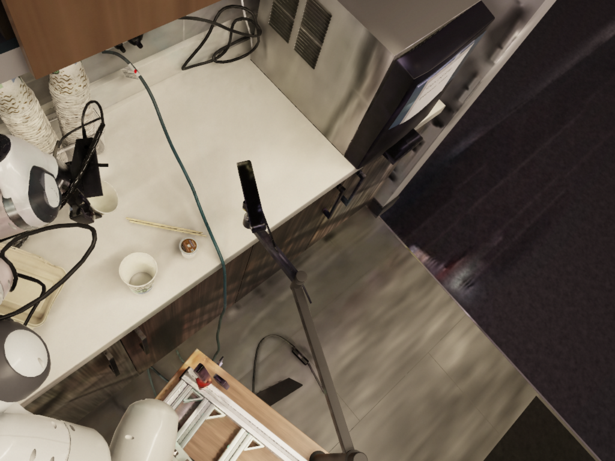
1. What distance is the paper cup at 146,266 from the camera at? In metres, please.
1.29 meters
2. From the camera's point of view, which is nearer: pixel 53,64 or pixel 167,121?
pixel 53,64
3. Could you tell me how far apart the paper cup at 146,266 and pixel 53,64 really are? In metres, please.
0.61 meters
4. At what distance from the camera does pixel 239,446 appear? In metres, please.
1.26 meters
5. More than 0.92 meters between the camera and pixel 148,117? Answer yes or no.
yes
